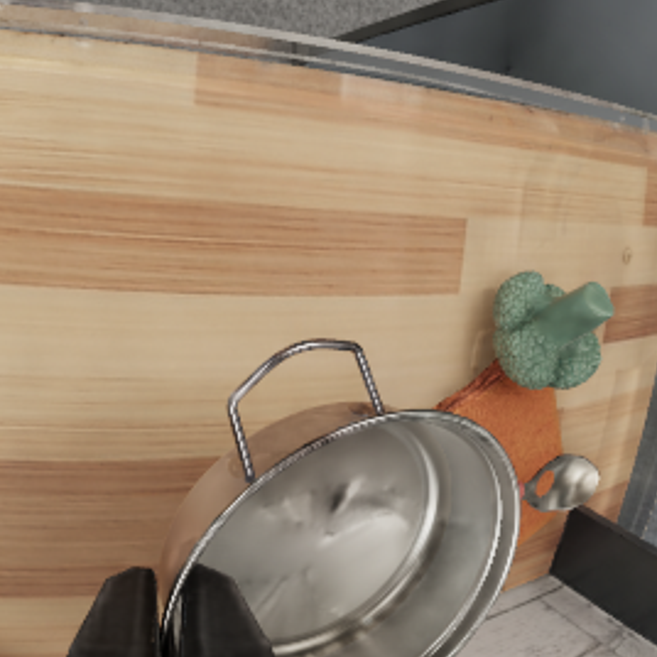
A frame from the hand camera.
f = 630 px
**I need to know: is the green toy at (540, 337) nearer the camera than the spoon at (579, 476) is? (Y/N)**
Y

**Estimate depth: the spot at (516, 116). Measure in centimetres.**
around 25.4 centimetres

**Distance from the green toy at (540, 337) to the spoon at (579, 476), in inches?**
around 4.3 inches

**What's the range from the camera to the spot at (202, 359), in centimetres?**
around 21.1 centimetres

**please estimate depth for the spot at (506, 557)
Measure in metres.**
around 0.176 metres

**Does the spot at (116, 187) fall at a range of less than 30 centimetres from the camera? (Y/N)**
Y

